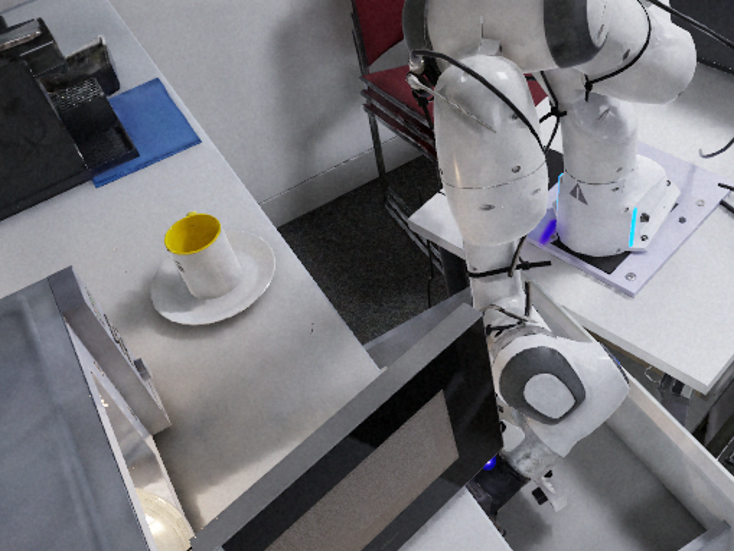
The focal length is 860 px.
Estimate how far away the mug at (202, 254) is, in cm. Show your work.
True span ≈ 12.2 cm
Edge pixels: (184, 218), (223, 295)
Span in the image = √((223 - 184)² + (295 - 218)²) = 86 px
Distance from the camera = focal length × true span / span in the image = 860 × 12.2 / 86 = 122.0 cm
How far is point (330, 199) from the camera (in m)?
2.743
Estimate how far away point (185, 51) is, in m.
2.200
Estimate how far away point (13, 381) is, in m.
0.860
